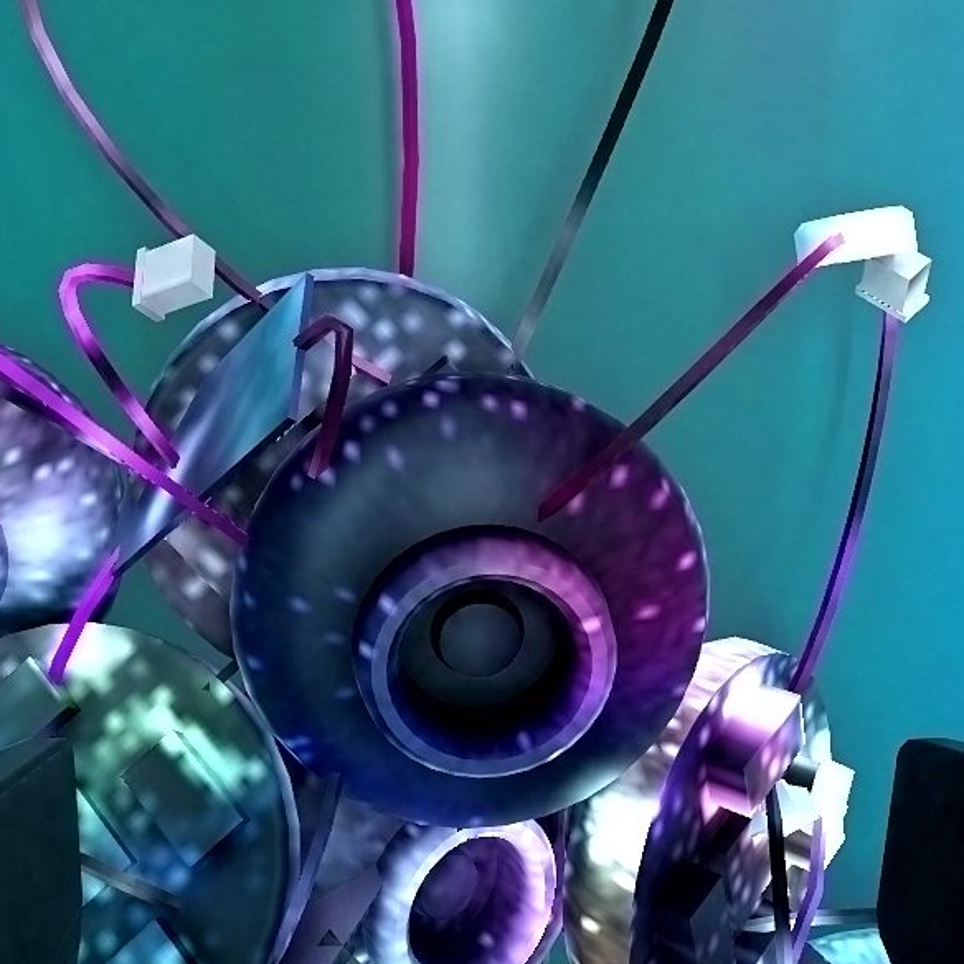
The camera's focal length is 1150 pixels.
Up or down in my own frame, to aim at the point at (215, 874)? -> Down
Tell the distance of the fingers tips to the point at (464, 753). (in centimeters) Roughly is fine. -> 2 centimetres
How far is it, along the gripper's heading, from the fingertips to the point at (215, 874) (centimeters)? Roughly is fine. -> 2 centimetres
